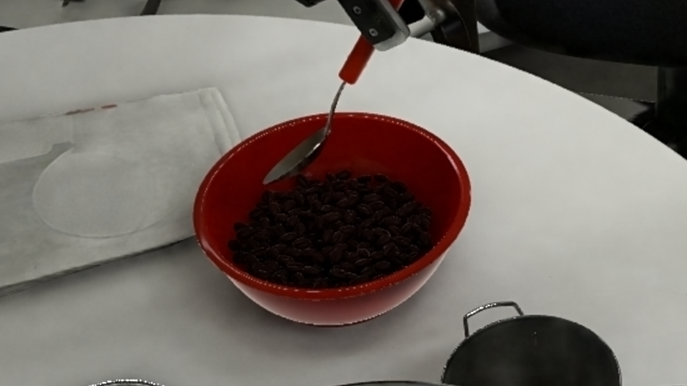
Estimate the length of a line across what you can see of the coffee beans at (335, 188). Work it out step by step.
Actual span ≈ 3.3 cm
Edge pixels: (307, 202), (355, 179)
Apparent span = sqrt((355 - 307)^2 + (202 - 179)^2) = 53 px
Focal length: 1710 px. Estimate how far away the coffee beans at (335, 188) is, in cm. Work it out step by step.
Distance from the camera = focal length * actual span / apparent span = 1710 * 3.3 / 53 = 106.5 cm
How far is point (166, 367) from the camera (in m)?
0.974
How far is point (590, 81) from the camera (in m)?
2.400
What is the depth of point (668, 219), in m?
1.078
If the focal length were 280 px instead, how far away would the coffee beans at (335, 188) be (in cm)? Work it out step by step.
Distance from the camera = focal length * actual span / apparent span = 280 * 3.3 / 53 = 17.4 cm
